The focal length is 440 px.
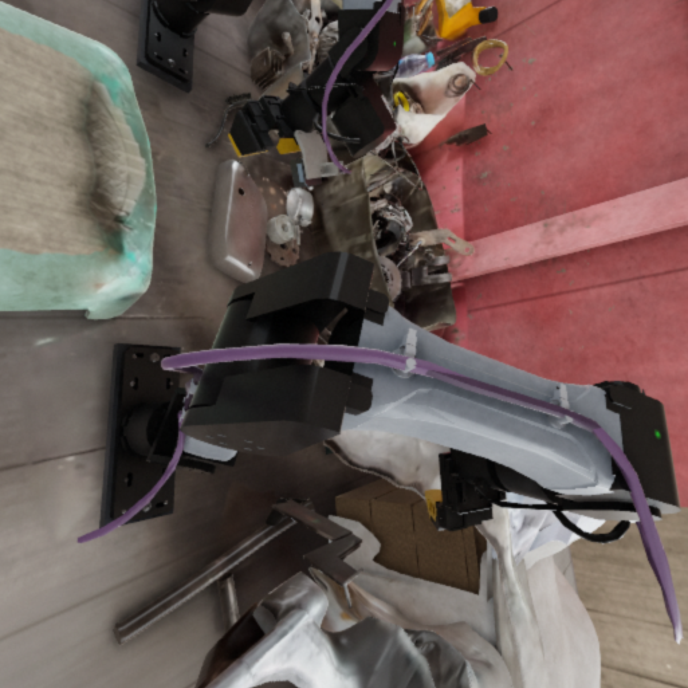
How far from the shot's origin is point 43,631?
525 mm

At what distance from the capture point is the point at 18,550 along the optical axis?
0.515 metres

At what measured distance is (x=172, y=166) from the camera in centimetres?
68.8

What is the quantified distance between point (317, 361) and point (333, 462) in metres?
0.195

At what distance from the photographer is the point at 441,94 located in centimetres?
99.4

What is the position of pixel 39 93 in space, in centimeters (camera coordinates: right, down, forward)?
(-30.5, -25.6, 44.6)

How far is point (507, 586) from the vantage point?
1.792 ft

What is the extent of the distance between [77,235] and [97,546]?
1.192ft

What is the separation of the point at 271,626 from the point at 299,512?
0.622 ft

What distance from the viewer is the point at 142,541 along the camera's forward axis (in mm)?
606

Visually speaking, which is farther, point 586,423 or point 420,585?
point 420,585

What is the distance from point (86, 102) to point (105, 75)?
0.047 metres

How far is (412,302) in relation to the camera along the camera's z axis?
3.444 feet

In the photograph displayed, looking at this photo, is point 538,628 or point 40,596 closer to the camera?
point 40,596

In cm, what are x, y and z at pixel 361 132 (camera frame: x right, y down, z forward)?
(2.5, -28.3, 55.8)

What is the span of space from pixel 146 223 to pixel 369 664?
1.766ft

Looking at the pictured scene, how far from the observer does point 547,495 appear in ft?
1.085

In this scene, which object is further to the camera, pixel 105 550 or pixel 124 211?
pixel 105 550

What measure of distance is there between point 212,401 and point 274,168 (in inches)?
28.05

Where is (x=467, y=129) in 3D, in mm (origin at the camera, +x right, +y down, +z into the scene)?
(288, -499, 951)

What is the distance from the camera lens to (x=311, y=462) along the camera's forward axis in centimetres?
83.0

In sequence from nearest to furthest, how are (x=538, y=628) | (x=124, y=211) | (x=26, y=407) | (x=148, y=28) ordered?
(x=124, y=211) → (x=26, y=407) → (x=148, y=28) → (x=538, y=628)

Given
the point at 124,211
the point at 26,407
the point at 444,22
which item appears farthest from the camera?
the point at 444,22
